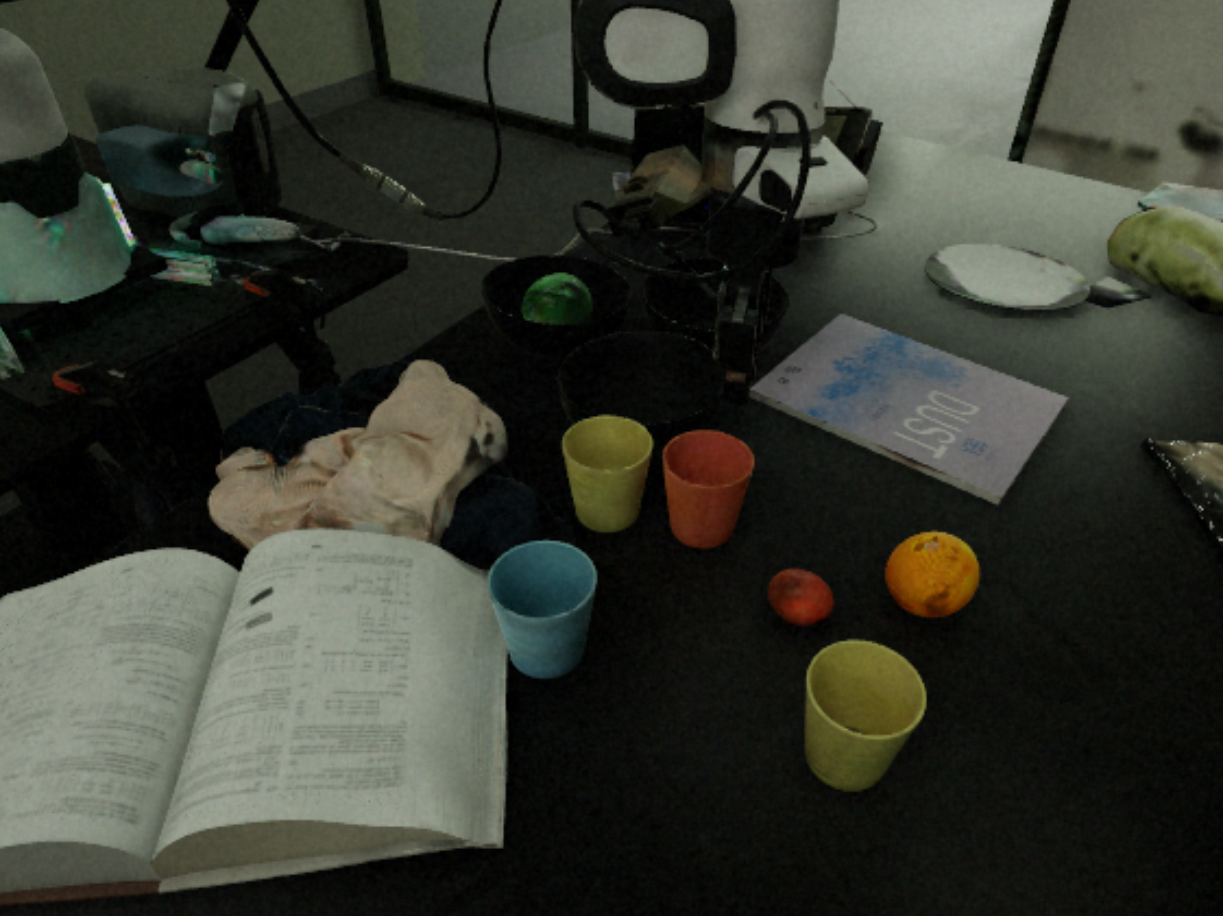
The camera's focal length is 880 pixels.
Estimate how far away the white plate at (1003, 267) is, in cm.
113.6
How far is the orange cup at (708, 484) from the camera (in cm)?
76.7
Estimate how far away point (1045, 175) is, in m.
1.506
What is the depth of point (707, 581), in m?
0.749
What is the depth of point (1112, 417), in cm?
96.5
